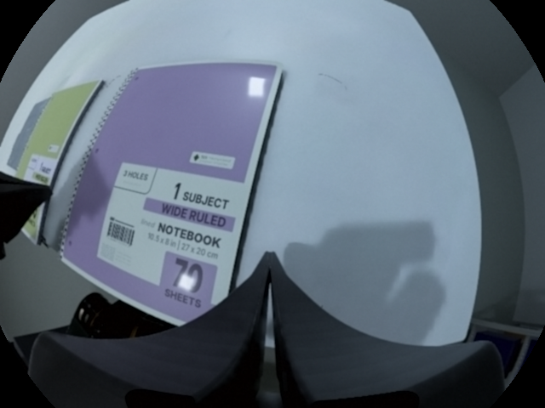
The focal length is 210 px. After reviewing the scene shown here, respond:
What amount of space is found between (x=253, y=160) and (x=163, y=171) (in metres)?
0.078

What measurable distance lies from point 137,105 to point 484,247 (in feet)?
5.943

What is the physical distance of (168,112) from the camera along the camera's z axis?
17.1cm

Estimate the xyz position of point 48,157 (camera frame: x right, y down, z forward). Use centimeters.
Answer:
(-32.9, -6.8, 16.5)

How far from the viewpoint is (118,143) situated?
16.5cm

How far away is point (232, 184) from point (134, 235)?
0.095 m

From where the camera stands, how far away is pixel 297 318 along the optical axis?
0.155 ft

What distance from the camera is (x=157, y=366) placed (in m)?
0.015

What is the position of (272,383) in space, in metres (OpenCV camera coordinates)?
(0.002, 0.858, 0.715)

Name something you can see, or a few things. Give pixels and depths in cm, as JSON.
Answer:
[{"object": "green notebook", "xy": [53, 150], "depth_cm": 16.7}, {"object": "purple notebook", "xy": [157, 208], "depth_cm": 14.9}]

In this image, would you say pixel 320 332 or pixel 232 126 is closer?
pixel 320 332

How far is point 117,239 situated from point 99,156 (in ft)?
0.320

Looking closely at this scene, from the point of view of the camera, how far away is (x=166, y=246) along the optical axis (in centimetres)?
14.3

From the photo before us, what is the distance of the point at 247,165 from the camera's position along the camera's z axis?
15.8cm

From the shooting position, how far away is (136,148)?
0.533 feet

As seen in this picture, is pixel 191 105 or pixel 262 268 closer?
pixel 262 268

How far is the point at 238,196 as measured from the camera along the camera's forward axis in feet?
0.498
